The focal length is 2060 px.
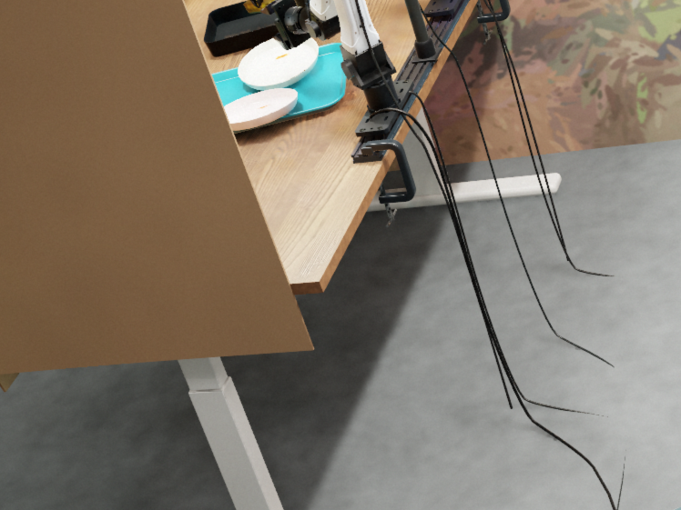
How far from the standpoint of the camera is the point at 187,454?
4.689 meters

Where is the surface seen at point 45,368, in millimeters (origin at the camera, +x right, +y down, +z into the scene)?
(-576, 222, 4016)

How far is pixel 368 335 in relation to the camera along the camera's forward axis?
16.022 ft

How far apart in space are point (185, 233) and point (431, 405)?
41.05 inches

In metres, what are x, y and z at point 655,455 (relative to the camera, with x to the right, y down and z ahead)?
(0.636, 0.405, 4.185)

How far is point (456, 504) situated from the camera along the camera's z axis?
4.242m

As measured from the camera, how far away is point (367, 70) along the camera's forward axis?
4.063 m

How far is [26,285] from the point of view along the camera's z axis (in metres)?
3.909

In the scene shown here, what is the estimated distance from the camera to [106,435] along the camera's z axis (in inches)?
191.08

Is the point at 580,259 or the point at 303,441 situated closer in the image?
the point at 303,441

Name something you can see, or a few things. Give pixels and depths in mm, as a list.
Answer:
- pale pink plate (254, 116): 4306 mm

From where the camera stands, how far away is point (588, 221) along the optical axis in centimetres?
502.5

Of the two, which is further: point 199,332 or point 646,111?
point 646,111

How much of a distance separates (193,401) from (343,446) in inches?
19.79

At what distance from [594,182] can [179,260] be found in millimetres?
1704

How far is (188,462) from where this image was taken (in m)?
4.659

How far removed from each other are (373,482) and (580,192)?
1.129 meters

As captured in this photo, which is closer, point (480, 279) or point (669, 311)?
point (669, 311)
